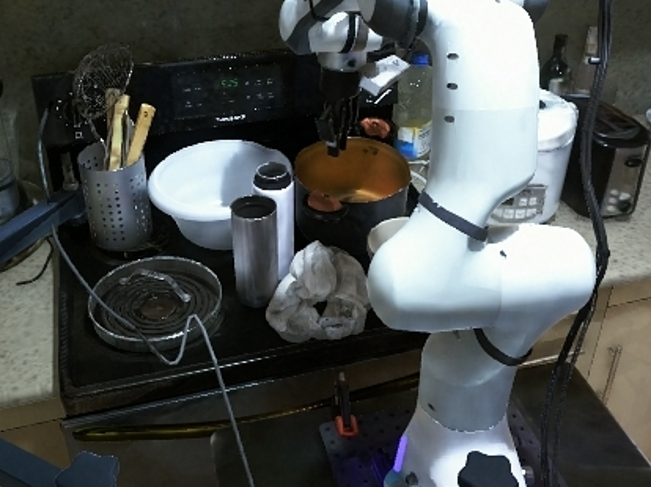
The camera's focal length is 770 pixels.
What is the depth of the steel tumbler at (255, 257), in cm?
138.2
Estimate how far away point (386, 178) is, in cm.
159.5
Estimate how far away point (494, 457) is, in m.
0.550
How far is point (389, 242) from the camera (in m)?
0.834
